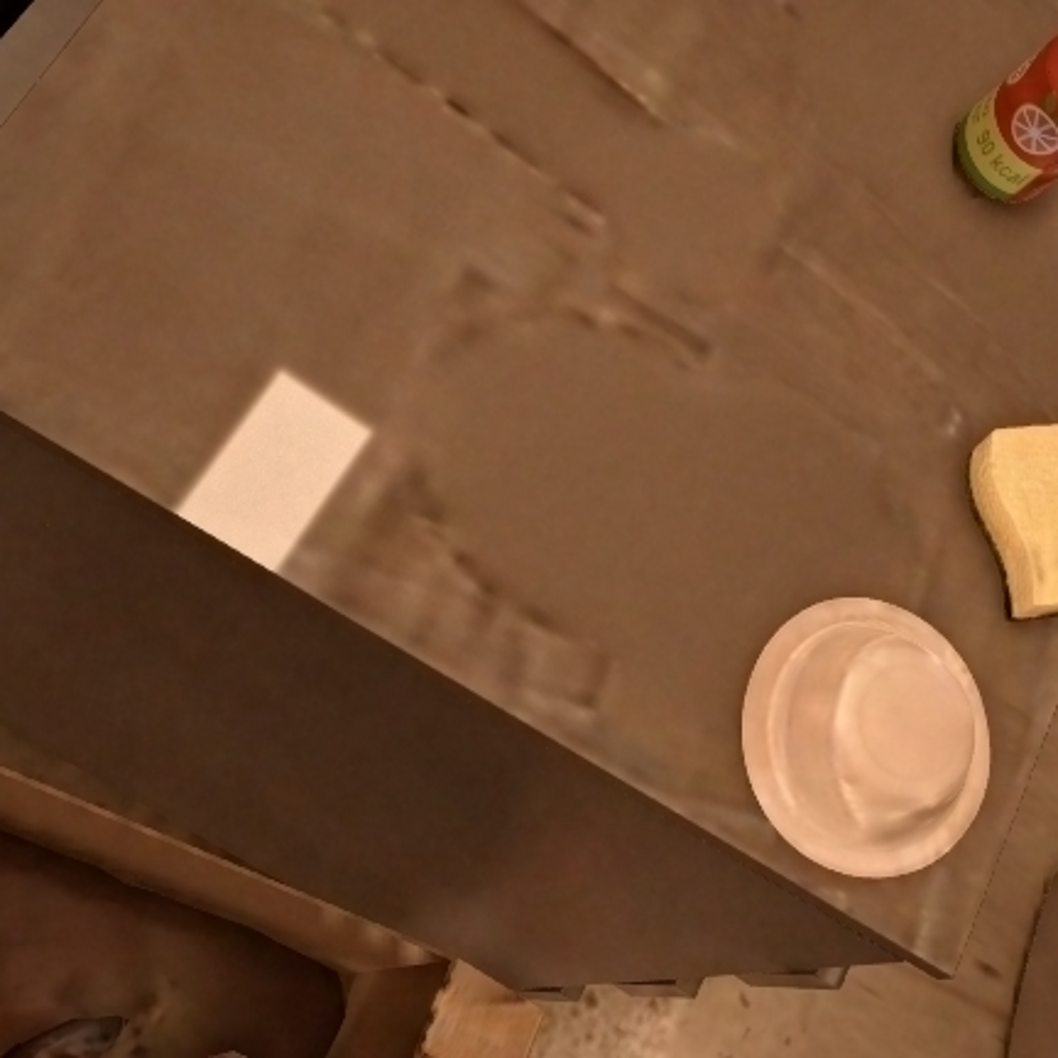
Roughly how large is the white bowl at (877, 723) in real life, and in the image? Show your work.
Real size ~ 15.1 cm
Opposite edges: (865, 597), (865, 876)
Apparent size = 876 - 597 = 279 px
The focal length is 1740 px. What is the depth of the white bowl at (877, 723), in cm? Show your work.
Distance = focal length * real size / apparent size = 1740 * 15.1 / 279 = 94.2 cm
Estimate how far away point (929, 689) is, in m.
0.908
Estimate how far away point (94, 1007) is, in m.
1.396
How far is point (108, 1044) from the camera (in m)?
1.357
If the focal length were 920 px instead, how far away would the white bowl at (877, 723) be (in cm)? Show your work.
Distance = focal length * real size / apparent size = 920 * 15.1 / 279 = 49.8 cm
